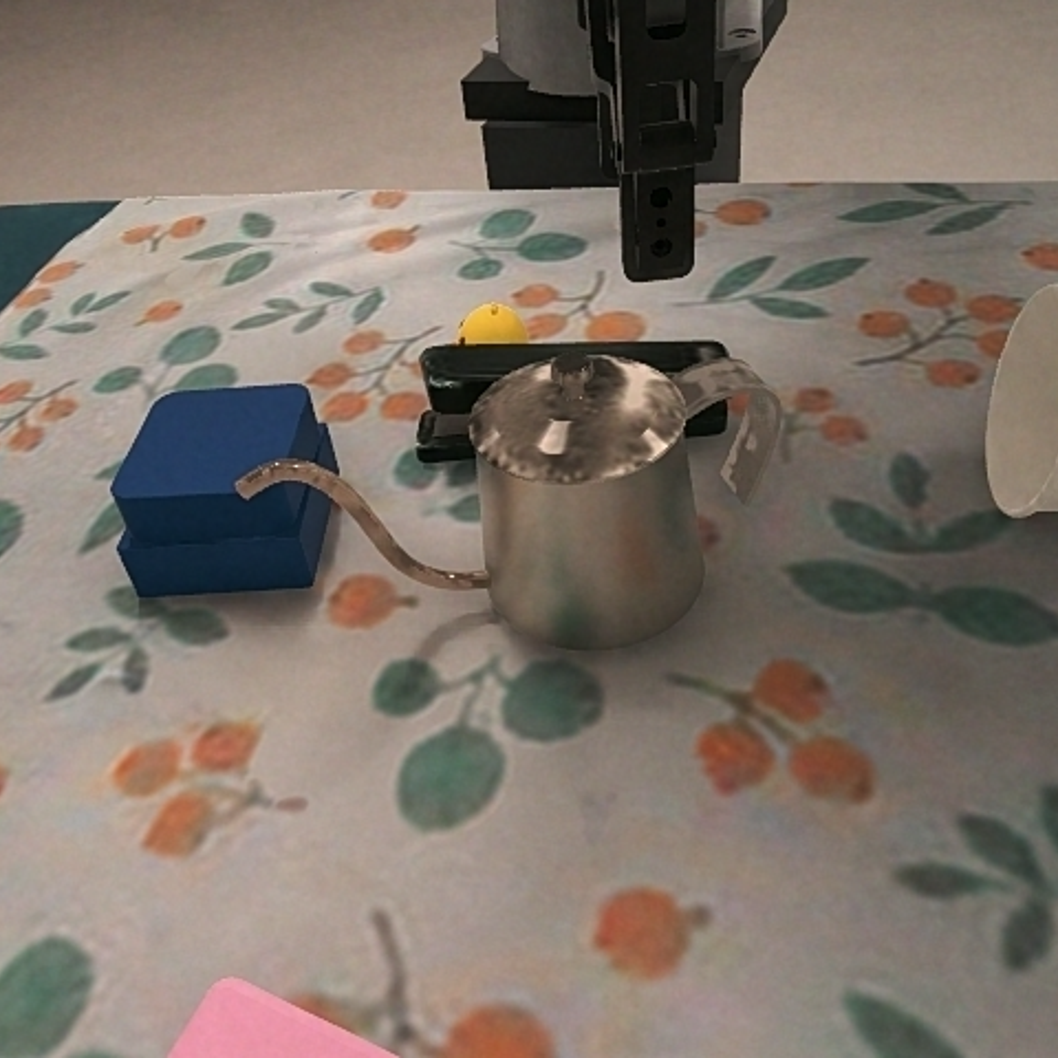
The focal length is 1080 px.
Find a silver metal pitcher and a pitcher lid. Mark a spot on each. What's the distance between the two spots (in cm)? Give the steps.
Silver metal pitcher: pixel (591, 567), depth ≈ 32.3 cm
Pitcher lid: pixel (547, 419), depth ≈ 31.5 cm
Offset in the image plane ≈ 4.6 cm
Depth offset = 32.3 - 31.5 = 0.8 cm
Distance = √(offset in the image plane² + depth offset²) = √(4.6² + 0.8²) = 4.7 cm
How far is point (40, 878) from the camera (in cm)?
31.3
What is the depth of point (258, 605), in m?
0.387
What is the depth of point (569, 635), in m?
0.343
